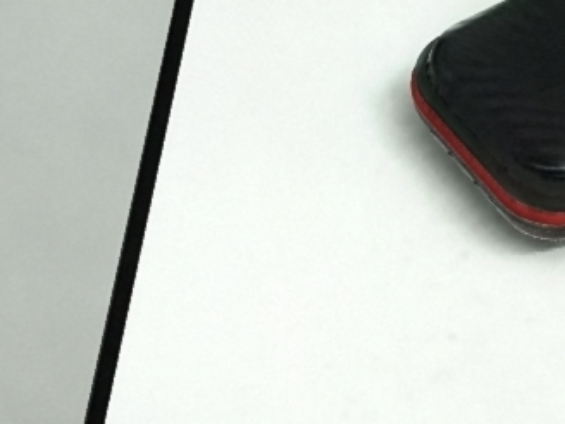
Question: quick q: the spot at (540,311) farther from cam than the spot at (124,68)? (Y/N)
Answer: Y.

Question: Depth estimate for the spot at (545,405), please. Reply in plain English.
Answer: Somewhere near 84.9 cm.

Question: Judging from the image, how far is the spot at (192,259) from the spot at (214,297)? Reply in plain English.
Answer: It comes to 1.5 cm.

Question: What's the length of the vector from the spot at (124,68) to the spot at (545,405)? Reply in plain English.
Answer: I get 44.3 cm.

